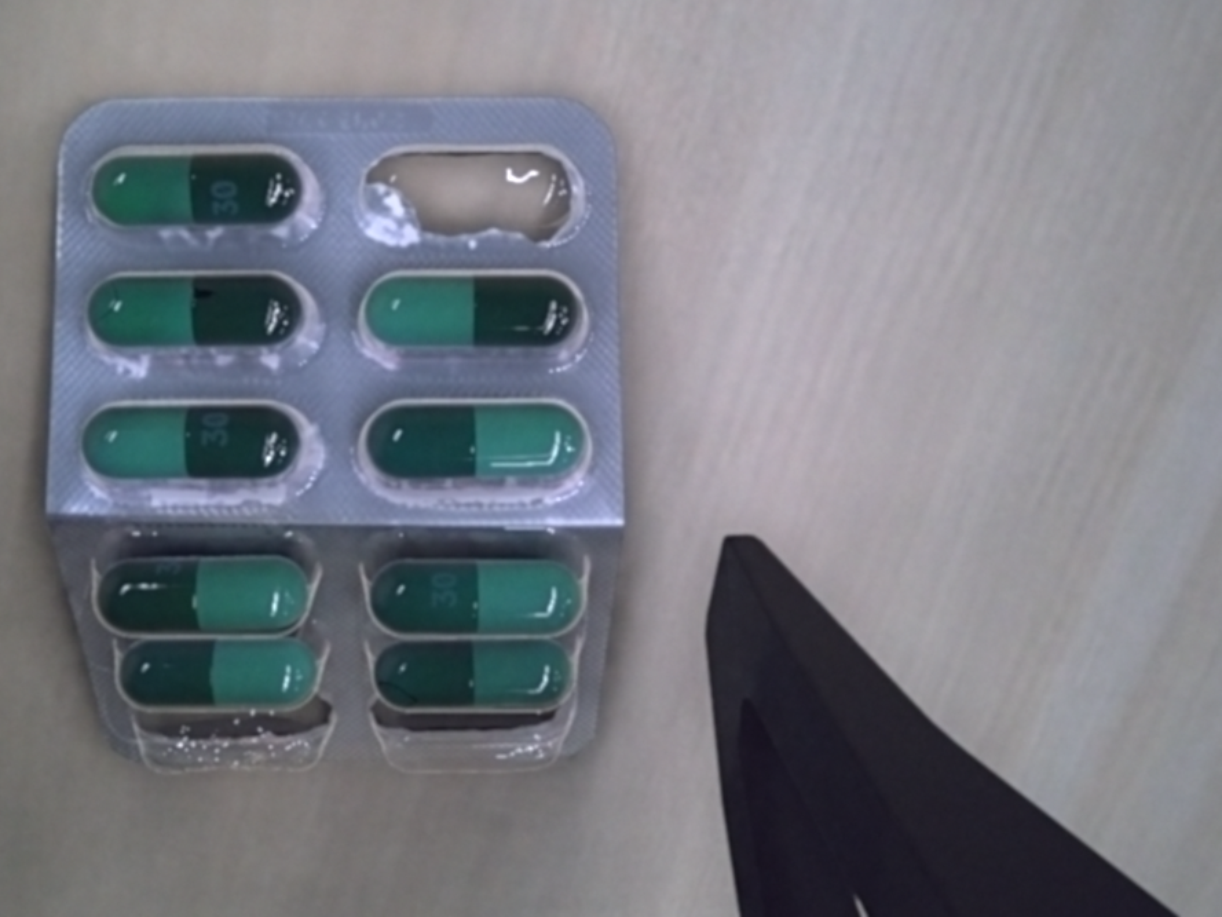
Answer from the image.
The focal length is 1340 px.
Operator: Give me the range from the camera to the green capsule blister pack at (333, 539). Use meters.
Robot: Close to 0.131 m.
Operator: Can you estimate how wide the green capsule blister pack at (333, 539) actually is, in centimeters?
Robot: Around 5.6 cm, I'd say.
